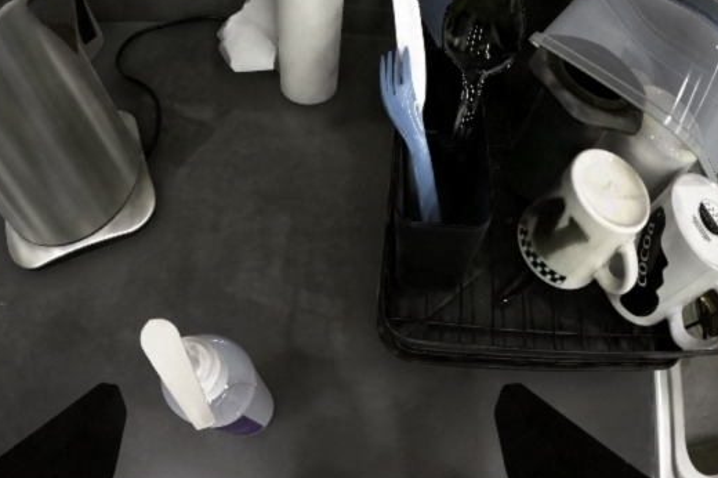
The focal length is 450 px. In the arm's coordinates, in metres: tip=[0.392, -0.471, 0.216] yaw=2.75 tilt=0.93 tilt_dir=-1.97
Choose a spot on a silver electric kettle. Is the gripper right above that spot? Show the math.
Silver electric kettle: at (39, 107)
Going straight down, the gripper lands at: (307, 440)
Offset right in the picture ≈ -0.187 m
Offset up in the picture ≈ 0.187 m
Picture right, in the arm's axes = (cos(yaw), sin(yaw)) = (cos(2.75), sin(2.75)) = (-0.924, 0.382)
Picture up, in the arm's axes = (-sin(yaw), cos(yaw)) = (-0.382, -0.924)
Move = offset right × picture right + offset up × picture up = -0.187 × (-0.924, 0.382) + 0.187 × (-0.382, -0.924) = (0.101, -0.244) m
Target = tip + move = (0.392, -0.471) + (0.101, -0.244) = (0.493, -0.715) m
Length of the move = √(0.101² + (-0.244)²) = 0.264 m
Lined up (within 0.02 m)? 0.264 ≥ 0.02, so no
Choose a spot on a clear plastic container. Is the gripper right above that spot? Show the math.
Clear plastic container: at (692, 84)
Going straight down, the gripper lands at: (307, 440)
Offset right in the picture ≈ 0.238 m
Offset up in the picture ≈ 0.155 m
Picture right, in the arm's axes = (cos(yaw), sin(yaw)) = (cos(2.75), sin(2.75)) = (-0.924, 0.382)
Picture up, in the arm's axes = (-sin(yaw), cos(yaw)) = (-0.382, -0.924)
Move = offset right × picture right + offset up × picture up = 0.238 × (-0.924, 0.382) + 0.155 × (-0.382, -0.924) = (-0.279, -0.052) m
Target = tip + move = (0.392, -0.471) + (-0.279, -0.052) = (0.113, -0.523) m
Length of the move = √((-0.279)² + (-0.052)²) = 0.284 m
Lined up (within 0.02 m)? 0.284 ≥ 0.02, so no
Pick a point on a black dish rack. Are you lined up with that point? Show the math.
Black dish rack: at (546, 354)
Going straight down, the gripper lands at: (307, 440)
Offset right in the picture ≈ 0.137 m
Offset up in the picture ≈ 0.034 m
Picture right, in the arm's axes = (cos(yaw), sin(yaw)) = (cos(2.75), sin(2.75)) = (-0.924, 0.382)
Picture up, in the arm's axes = (-sin(yaw), cos(yaw)) = (-0.382, -0.924)
Move = offset right × picture right + offset up × picture up = 0.137 × (-0.924, 0.382) + 0.034 × (-0.382, -0.924) = (-0.140, 0.021) m
Target = tip + move = (0.392, -0.471) + (-0.140, 0.021) = (0.252, -0.450) m
Length of the move = √((-0.140)² + 0.021²) = 0.142 m
Lined up (within 0.02 m)? 0.142 ≥ 0.02, so no
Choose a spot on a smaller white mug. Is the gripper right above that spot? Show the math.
Smaller white mug: at (576, 253)
Going straight down, the gripper lands at: (307, 440)
Offset right in the picture ≈ 0.196 m
Offset up in the picture ≈ 0.109 m
Picture right, in the arm's axes = (cos(yaw), sin(yaw)) = (cos(2.75), sin(2.75)) = (-0.924, 0.382)
Picture up, in the arm's axes = (-sin(yaw), cos(yaw)) = (-0.382, -0.924)
Move = offset right × picture right + offset up × picture up = 0.196 × (-0.924, 0.382) + 0.109 × (-0.382, -0.924) = (-0.223, -0.026) m
Target = tip + move = (0.392, -0.471) + (-0.223, -0.026) = (0.169, -0.497) m
Length of the move = √((-0.223)² + (-0.026)²) = 0.225 m
Lined up (within 0.02 m)? 0.225 ≥ 0.02, so no
